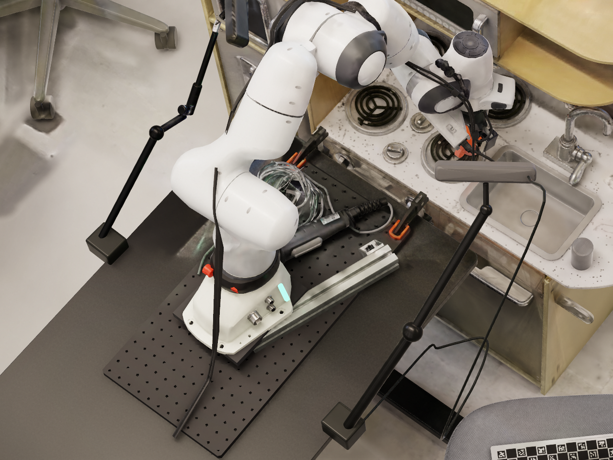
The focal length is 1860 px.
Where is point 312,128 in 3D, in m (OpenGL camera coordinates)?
(0.014, 0.219, -4.023)

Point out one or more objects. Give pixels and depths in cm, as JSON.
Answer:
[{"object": "tap spout", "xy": [574, 111], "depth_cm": 375.9}, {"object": "grey cylinder", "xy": [579, 249], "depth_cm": 373.9}, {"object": "chair", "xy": [38, 101], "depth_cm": 471.6}]

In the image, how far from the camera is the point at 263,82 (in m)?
3.200

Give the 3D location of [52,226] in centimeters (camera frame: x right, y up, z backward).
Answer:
(-63.0, 0.9, -462.0)

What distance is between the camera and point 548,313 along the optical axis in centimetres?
391.7

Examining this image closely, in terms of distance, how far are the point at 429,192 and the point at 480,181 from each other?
0.777 m

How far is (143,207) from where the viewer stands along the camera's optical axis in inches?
181.97

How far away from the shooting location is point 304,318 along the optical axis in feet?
11.793

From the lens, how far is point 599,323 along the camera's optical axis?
14.206 ft

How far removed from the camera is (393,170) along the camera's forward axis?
12.940 feet

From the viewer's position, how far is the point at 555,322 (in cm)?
400.5

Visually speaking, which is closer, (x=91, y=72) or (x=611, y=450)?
(x=611, y=450)

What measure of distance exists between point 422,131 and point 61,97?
1.215 meters

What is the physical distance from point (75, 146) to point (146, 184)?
0.223 m

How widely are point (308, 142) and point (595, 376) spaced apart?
98.5cm

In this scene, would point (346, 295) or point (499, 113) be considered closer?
point (346, 295)

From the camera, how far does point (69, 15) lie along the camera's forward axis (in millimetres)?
4936
